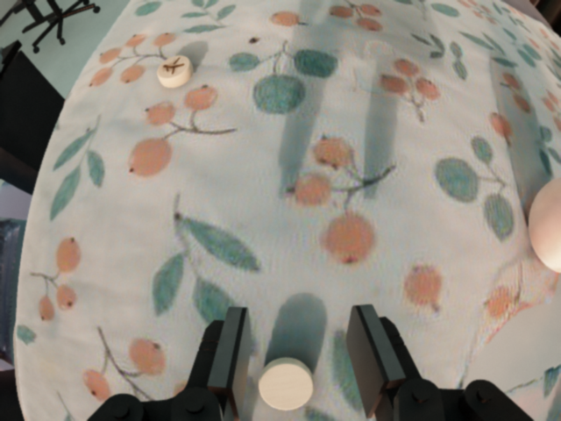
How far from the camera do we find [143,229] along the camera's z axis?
13.3 centimetres

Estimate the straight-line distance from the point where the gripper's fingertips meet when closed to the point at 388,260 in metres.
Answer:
0.065

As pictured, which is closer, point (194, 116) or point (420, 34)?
point (194, 116)

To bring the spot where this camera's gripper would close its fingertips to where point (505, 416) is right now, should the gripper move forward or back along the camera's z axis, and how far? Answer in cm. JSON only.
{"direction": "back", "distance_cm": 5.5}

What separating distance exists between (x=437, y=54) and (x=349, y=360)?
23.8cm

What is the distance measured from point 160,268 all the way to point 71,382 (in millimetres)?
100

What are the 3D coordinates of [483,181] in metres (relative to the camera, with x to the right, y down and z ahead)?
(0.133, -0.019, 0.143)

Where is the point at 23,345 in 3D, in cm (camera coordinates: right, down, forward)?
(-17.2, 9.0, 10.6)

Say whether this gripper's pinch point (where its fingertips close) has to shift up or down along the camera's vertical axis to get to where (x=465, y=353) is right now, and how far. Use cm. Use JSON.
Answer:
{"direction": "down", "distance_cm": 3.6}

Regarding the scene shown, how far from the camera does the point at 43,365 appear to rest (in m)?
0.104

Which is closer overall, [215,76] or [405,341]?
[405,341]

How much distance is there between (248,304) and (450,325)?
10.9 cm

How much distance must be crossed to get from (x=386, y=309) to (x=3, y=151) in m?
0.469

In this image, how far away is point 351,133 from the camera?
0.151 metres

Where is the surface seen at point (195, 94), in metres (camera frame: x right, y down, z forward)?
(-0.056, -0.076, 0.160)

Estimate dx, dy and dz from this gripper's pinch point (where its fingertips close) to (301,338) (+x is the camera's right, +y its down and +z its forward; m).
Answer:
(0.003, 0.016, 0.028)

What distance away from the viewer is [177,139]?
0.491 feet

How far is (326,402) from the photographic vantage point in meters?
0.109

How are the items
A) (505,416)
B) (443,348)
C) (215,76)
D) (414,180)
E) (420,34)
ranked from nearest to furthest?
(505,416)
(443,348)
(414,180)
(215,76)
(420,34)

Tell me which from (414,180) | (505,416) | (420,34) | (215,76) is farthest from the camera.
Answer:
(420,34)

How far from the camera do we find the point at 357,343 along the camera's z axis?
0.277ft

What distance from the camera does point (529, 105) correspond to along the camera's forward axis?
16.7 centimetres

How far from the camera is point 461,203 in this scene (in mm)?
139

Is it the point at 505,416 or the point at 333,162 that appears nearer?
the point at 505,416

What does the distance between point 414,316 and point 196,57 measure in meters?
0.218

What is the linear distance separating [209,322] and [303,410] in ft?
0.212

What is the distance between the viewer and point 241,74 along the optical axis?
166 millimetres
